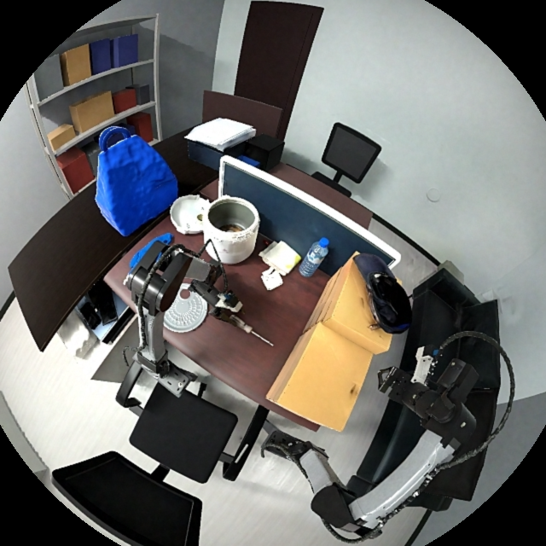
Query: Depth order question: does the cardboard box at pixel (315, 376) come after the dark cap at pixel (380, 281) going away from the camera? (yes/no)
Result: No
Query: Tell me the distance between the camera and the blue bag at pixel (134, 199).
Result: 714 mm
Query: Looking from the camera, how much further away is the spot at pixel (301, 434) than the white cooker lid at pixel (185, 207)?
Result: 236 mm
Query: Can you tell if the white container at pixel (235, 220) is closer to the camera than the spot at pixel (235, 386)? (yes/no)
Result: No
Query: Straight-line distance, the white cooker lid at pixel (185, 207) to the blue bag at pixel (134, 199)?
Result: 263 mm
